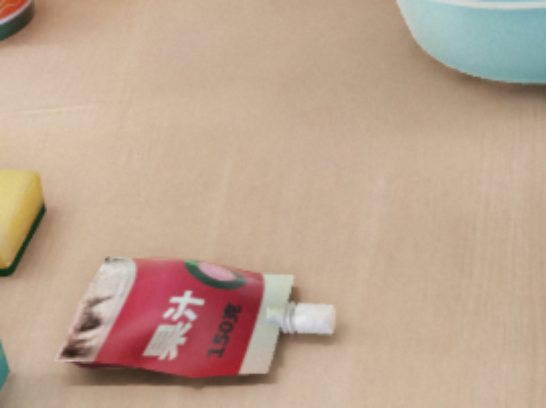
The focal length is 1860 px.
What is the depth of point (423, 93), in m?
1.116
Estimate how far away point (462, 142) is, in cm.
106.7
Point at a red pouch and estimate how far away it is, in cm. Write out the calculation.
Position in the image: (134, 330)
Edges: (77, 309), (294, 326)
Apparent size = √((294 - 77)² + (326 - 309)²) = 218 px
True size ≈ 11.4 cm
Distance from the camera = focal length · true size / apparent size = 1860 · 11.4 / 218 = 97.3 cm
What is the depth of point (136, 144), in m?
1.126
